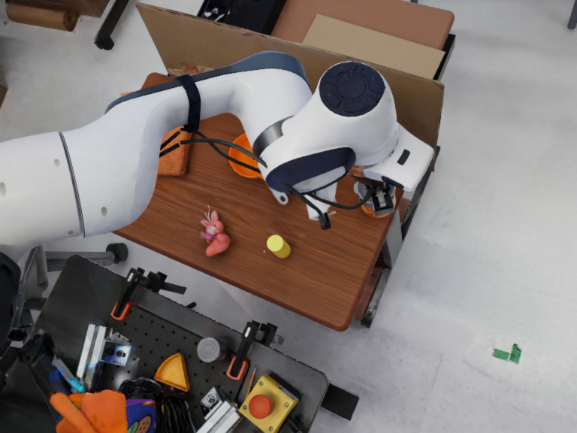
Distance between the yellow wedge tray seen at <173, 375> and the yellow emergency stop box seen at <264, 411> please
(a) 22.3 centimeters
(b) 11.3 centimeters
(c) 5.8 centimeters
(d) 43.8 centimeters
Answer: a
How far away does the yellow emergency stop box seen at <264, 411> sit from the point where this was shot?
(a) 46.5 centimeters
(b) 87.9 centimeters
(c) 166.3 centimeters
Answer: b
I'd like the distance from the camera to the yellow wedge tray seen at <173, 375>.
(a) 54.5 centimeters
(b) 101.7 centimeters
Answer: b
Can you tell how far the spot at pixel <400, 241> is from the camera?
(a) 277.6 centimeters
(b) 90.7 centimeters
(c) 158.7 centimeters
(d) 485.5 centimeters
Answer: c
How far apart, point to point, are the bar clamp seen at <251, 334> and the pink plush toy seen at <218, 242>?
(a) 8.3 centimeters
(b) 17.5 centimeters
Answer: b
If I'm looking through this camera, how far away is the pink plush toy seen at <218, 242>?
(a) 217.9 centimeters
(b) 100.0 centimeters
(c) 45.9 centimeters
(d) 21.0 centimeters
Answer: b
Is the bar clamp seen at <251, 334> less than 60 centimeters out from the lens?
(a) Yes
(b) No
Answer: b
Say the depth of the spot at pixel <365, 218>.
(a) 152.8 centimeters
(b) 98.6 centimeters
Answer: b
